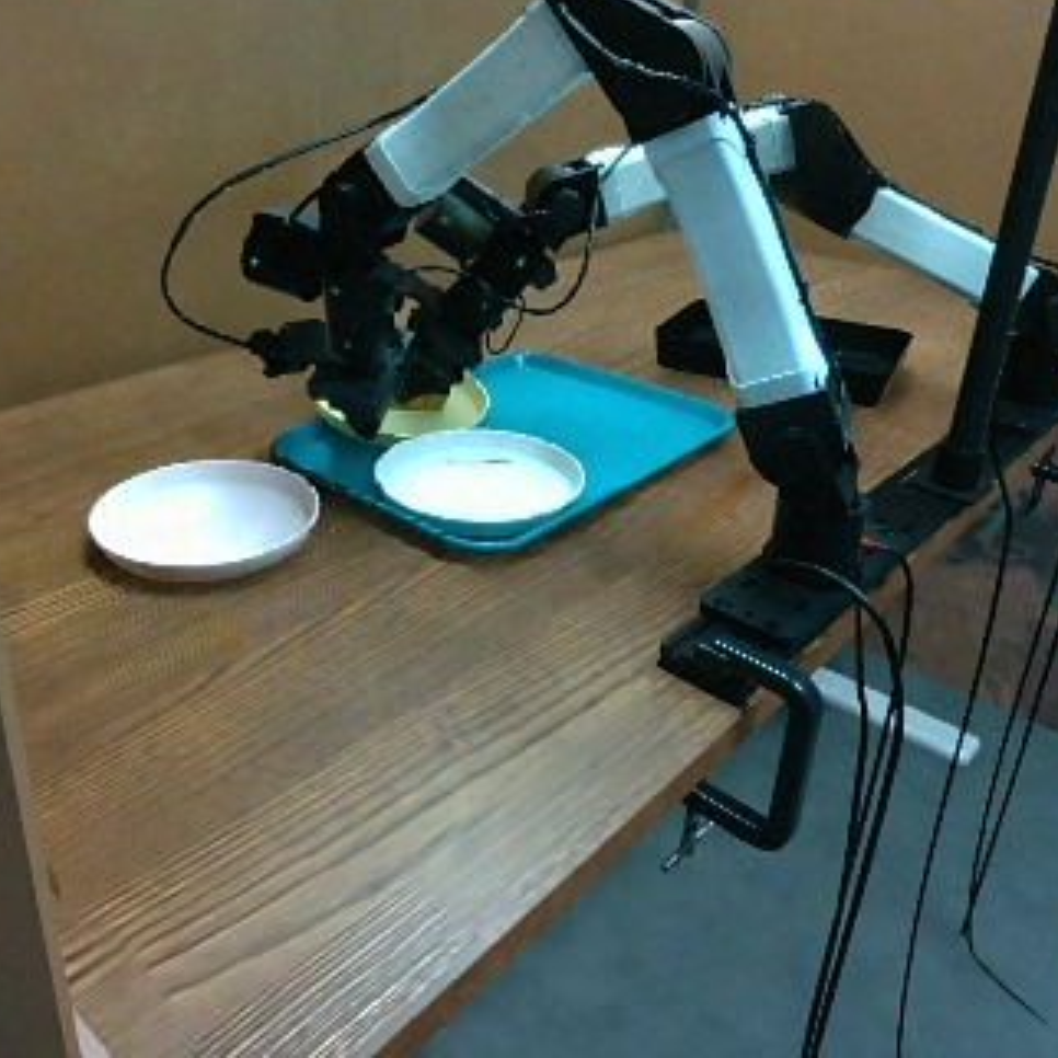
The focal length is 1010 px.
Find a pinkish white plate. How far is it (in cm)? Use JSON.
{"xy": [192, 540], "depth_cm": 82.1}
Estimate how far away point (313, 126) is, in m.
1.272
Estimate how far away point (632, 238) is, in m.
1.849
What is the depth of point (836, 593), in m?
0.711
